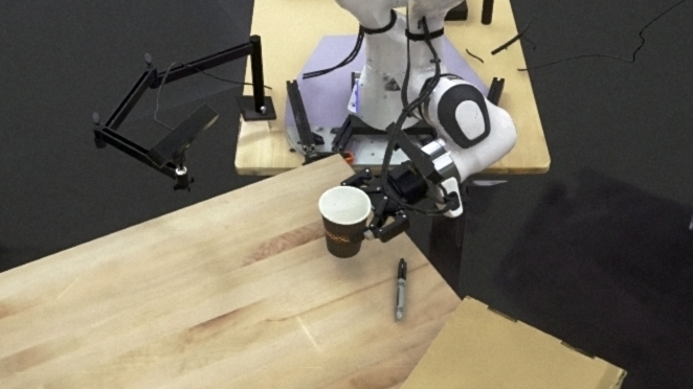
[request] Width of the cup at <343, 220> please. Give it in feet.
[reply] 0.3 ft
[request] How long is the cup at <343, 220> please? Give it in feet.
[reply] 0.4 ft
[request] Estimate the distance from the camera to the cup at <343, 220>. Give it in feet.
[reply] 5.5 ft
